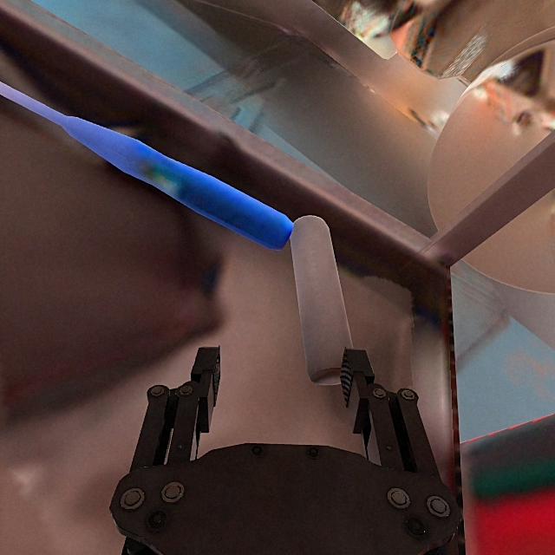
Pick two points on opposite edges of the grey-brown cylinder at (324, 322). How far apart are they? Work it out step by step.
True size ≈ 13.3 cm
Endpoints: (311, 216), (333, 384)
Size in pixels = √((333 − 311)² + (384 − 216)²) = 169 px
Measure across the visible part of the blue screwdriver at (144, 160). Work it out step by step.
True size ≈ 2.5 cm
Endpoints: (135, 177), (151, 147)
Size in pixels = √((151 − 135)² + (177 − 147)²) = 34 px
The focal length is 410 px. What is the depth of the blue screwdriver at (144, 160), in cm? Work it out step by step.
Depth = focal length × true size / size in pixels = 410 × 2.5 / 34 = 30.1 cm
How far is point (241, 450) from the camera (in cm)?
11.9
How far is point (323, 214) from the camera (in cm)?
37.9
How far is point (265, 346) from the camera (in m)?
0.283
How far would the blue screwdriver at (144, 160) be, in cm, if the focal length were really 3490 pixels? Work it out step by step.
Depth = focal length × true size / size in pixels = 3490 × 2.5 / 34 = 256.6 cm
